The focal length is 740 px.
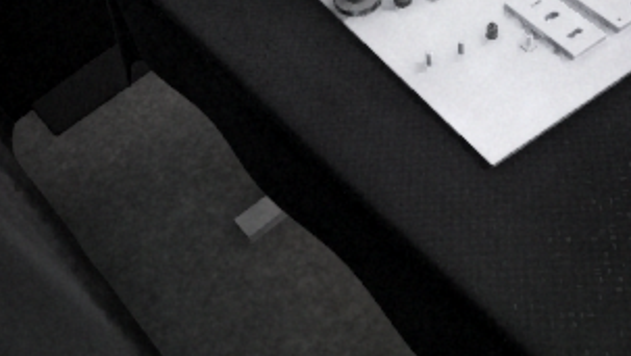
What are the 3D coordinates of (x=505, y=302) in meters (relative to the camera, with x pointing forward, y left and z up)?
(0.683, -0.174, -0.115)

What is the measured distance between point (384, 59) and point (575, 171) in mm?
258

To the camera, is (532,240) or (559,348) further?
(532,240)

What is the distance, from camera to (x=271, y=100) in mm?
872

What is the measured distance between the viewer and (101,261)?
1.75 meters

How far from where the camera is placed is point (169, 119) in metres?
1.96

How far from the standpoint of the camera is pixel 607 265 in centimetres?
68.6

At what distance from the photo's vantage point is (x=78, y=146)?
1.97m

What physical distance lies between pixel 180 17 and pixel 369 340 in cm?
82.1

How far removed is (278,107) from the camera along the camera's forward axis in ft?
2.84

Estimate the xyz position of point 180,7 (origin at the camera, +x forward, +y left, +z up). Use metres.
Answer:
(0.995, 0.183, 0.231)

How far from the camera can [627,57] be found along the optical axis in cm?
80.7

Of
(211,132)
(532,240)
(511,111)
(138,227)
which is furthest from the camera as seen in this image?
(211,132)

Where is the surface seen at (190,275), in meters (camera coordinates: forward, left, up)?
(1.686, 0.281, -0.219)

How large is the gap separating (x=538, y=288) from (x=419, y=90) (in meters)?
0.27

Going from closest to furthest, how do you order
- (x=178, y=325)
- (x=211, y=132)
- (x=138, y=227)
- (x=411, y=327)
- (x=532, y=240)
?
(x=532, y=240) < (x=411, y=327) < (x=178, y=325) < (x=138, y=227) < (x=211, y=132)

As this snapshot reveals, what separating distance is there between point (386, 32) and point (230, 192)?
969 millimetres

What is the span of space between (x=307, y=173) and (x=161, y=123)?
3.736ft

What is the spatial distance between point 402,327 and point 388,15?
391mm

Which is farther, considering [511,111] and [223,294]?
[223,294]

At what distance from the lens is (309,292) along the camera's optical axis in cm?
160.9

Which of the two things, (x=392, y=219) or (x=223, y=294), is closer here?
(x=392, y=219)

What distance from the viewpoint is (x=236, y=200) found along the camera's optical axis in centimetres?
177.7
